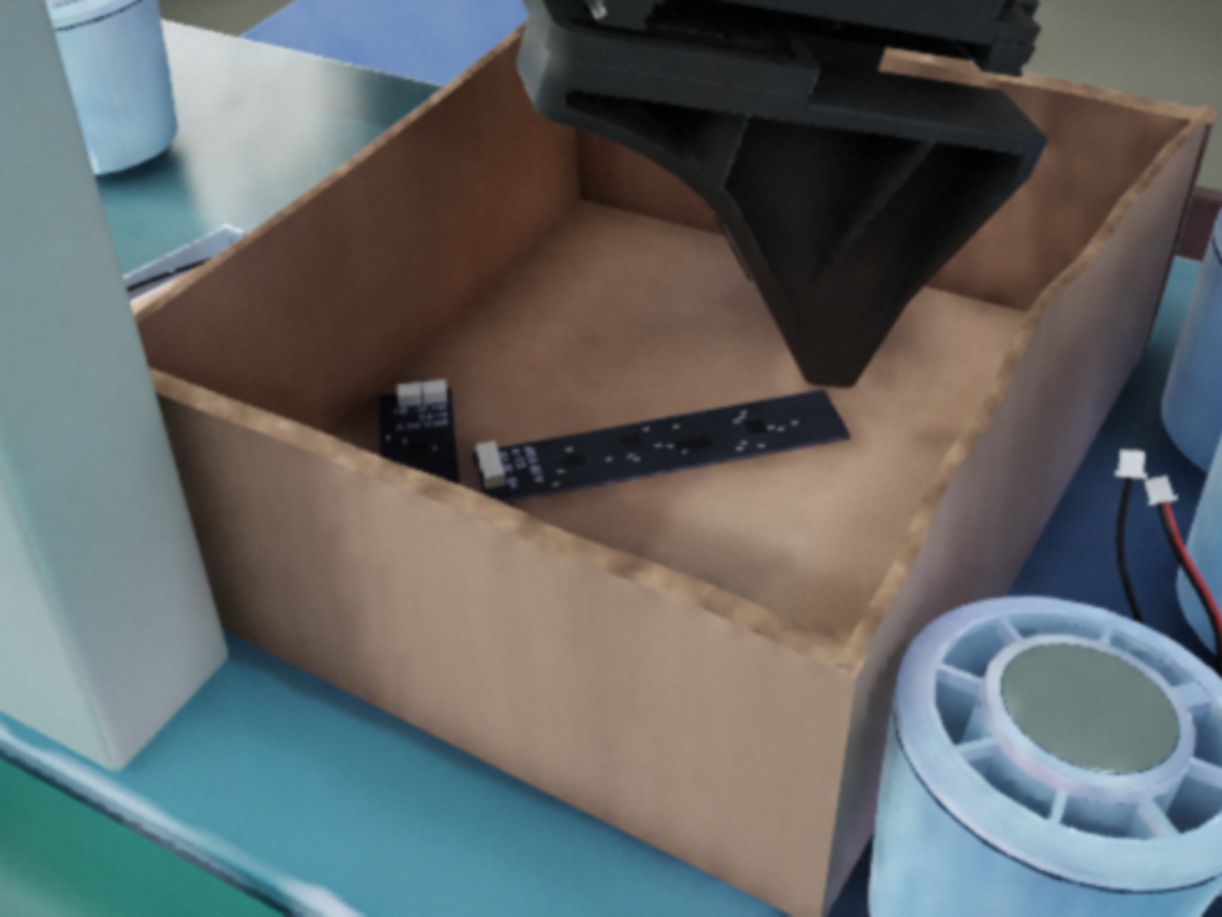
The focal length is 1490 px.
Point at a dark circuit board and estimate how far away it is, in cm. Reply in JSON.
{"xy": [671, 445], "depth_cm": 37.8}
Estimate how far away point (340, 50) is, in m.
1.27
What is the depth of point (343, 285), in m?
0.37
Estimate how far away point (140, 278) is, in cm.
40.9
